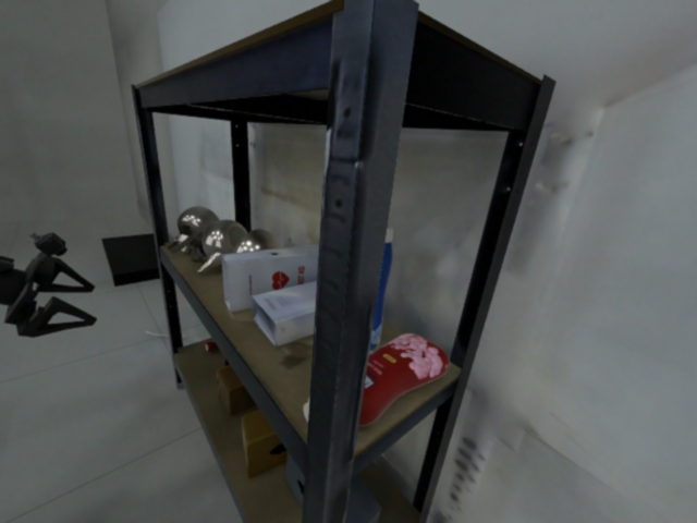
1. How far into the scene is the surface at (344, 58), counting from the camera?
208 mm
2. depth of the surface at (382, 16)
188 mm
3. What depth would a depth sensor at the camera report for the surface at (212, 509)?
785 mm
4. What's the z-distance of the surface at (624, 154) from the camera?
363 mm
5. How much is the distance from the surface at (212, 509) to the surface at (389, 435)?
680 mm
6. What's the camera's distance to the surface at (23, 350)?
1249 mm
